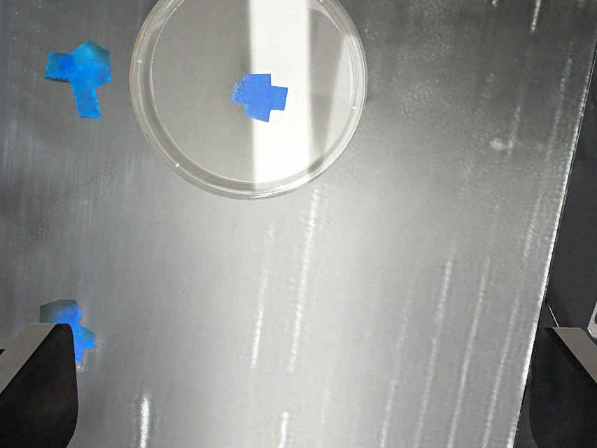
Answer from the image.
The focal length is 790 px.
| lens-to-point column 536, row 345 distance | 14.5 cm |
| measured depth of point column 5, row 381 | 11.9 cm |
| point column 572, row 334 camera range | 13.8 cm |
| point column 581, row 340 to point column 566, row 383 straight line | 1.0 cm |
| sensor-to-point column 595, row 393 distance | 11.7 cm |
